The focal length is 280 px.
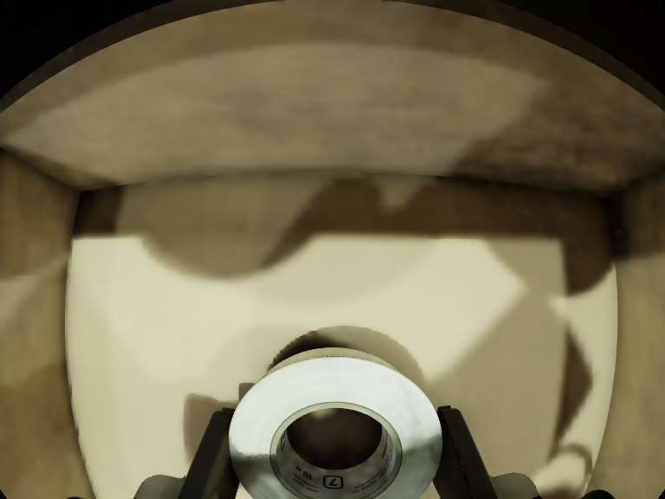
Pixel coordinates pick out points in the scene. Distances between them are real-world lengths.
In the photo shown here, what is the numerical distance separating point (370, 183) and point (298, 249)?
0.118 feet

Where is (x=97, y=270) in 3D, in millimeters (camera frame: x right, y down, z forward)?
(-106, 10, 96)

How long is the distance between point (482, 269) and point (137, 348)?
139 mm

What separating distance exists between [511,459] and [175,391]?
0.464 ft

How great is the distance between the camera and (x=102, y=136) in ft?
0.215

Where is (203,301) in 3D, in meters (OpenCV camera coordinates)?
(-0.047, 0.019, 0.094)

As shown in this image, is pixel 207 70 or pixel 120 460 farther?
pixel 120 460

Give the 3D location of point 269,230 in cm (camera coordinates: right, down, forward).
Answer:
(-2.2, -0.7, 9.9)

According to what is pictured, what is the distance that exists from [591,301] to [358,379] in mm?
119

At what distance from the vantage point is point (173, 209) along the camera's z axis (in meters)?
0.101

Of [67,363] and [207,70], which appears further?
[67,363]

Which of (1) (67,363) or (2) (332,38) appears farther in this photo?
(1) (67,363)

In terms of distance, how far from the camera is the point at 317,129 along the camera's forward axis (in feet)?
0.248

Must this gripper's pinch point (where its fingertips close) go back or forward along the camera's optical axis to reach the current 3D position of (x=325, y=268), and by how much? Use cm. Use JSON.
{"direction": "forward", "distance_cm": 1.7}

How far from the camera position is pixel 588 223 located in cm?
9.8

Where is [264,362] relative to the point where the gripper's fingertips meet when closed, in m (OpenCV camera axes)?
(-0.024, -0.017, 0.011)

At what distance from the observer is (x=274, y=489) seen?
58 millimetres

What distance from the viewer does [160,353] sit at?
90 mm

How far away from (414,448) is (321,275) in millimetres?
62

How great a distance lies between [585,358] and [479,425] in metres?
0.063

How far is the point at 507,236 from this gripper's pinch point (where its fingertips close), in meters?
0.094

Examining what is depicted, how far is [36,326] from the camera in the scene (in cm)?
7.3

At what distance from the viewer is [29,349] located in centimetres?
6.6

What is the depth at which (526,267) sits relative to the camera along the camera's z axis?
9.5 centimetres

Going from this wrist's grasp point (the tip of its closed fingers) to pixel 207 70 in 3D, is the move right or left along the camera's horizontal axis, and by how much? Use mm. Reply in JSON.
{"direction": "left", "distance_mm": 29}
